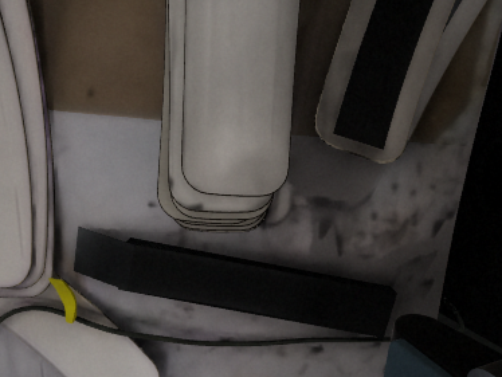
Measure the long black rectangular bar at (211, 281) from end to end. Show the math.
Actual size ≈ 22.5 cm
Opposite edges: (75, 252), (336, 308)
Size in the image = sqrt((336 - 75)^2 + (308 - 252)^2) = 267 px
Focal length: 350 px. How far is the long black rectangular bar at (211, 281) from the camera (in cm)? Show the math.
Depth = focal length * actual size / size in the image = 350 * 22.5 / 267 = 29.5 cm
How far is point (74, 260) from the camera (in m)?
0.307
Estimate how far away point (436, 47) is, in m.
0.265
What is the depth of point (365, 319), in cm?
29.6
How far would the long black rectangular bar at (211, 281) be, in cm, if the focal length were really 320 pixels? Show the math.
Depth = focal length * actual size / size in the image = 320 * 22.5 / 267 = 27.0 cm
